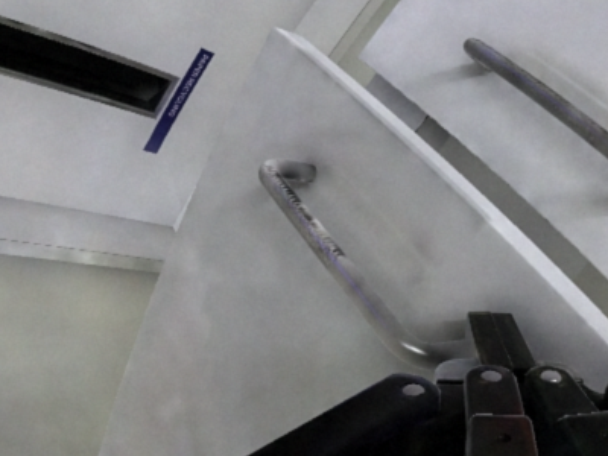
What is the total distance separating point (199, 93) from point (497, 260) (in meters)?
0.725

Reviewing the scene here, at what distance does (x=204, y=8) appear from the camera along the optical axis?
74.5 cm

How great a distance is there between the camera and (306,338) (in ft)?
0.778

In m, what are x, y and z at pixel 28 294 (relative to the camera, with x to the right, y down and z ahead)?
(-0.349, 0.072, 0.670)

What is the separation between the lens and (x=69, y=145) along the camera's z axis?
771 mm

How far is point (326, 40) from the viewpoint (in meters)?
0.786

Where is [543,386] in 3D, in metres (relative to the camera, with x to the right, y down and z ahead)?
(0.052, 0.034, 0.114)

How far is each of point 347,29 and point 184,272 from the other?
0.546m

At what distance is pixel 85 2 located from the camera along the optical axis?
65.5 centimetres

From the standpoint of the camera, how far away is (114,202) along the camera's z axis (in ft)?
2.875

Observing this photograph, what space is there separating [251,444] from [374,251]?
12.0 cm

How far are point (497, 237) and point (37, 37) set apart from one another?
1.166m

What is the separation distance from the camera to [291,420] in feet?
0.794

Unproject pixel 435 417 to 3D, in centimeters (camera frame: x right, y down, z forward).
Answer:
(2.7, 4.0, 11.4)

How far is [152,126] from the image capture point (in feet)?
2.714

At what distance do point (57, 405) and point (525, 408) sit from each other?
1.840 feet

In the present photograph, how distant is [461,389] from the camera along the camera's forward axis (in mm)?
125
